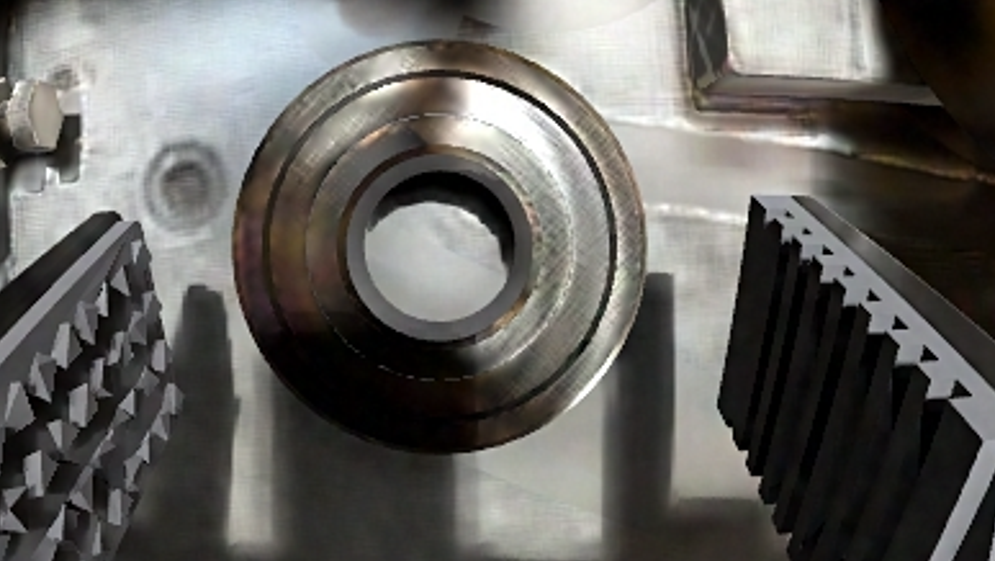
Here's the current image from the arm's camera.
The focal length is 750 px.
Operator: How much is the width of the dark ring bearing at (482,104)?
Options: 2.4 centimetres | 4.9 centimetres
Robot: 4.9 centimetres
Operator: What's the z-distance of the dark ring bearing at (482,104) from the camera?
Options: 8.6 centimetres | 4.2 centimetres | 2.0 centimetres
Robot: 8.6 centimetres
